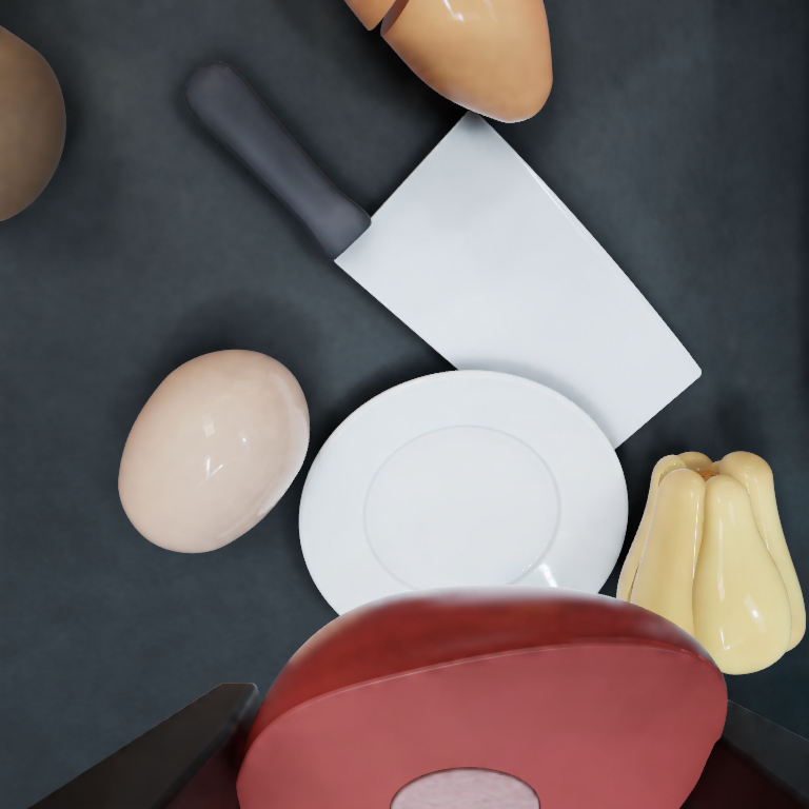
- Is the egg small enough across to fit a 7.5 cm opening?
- yep
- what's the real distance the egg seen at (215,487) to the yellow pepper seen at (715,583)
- ~13.0 cm
